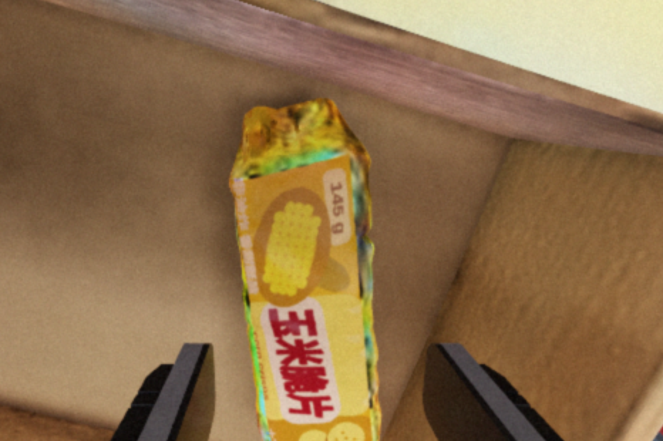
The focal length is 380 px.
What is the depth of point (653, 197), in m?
0.121
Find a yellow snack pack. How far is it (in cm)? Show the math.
Location: (327, 224)
Edge pixels: (242, 295), (372, 285)
Apparent size = sqrt((372 - 242)^2 + (295 - 285)^2) = 130 px
Actual size ≈ 5.8 cm
Distance from the camera = focal length * actual size / apparent size = 380 * 5.8 / 130 = 17.0 cm
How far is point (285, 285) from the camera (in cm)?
16.6
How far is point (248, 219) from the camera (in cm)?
15.9
